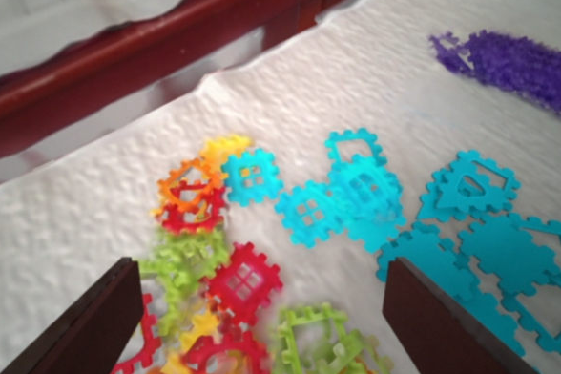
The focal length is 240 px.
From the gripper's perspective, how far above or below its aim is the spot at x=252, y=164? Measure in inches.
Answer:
Up 0.6 in.
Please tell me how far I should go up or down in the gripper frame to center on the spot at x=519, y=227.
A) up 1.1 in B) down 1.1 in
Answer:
B
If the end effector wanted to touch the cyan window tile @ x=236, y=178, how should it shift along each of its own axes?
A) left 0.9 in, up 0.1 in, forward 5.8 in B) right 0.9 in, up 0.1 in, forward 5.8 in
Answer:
A
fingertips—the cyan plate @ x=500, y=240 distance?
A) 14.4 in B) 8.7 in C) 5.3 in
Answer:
B
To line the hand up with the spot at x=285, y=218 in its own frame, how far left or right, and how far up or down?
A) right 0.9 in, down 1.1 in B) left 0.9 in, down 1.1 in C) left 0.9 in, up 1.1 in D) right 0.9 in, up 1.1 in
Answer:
A
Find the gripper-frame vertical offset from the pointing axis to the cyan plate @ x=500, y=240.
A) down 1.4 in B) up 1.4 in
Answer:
A
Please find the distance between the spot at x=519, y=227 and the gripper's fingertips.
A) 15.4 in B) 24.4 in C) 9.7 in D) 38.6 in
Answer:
C
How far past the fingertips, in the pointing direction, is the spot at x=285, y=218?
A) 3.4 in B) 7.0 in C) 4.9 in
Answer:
C
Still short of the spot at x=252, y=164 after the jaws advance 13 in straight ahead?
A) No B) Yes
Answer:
A
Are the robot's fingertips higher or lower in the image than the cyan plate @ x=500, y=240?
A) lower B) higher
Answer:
A
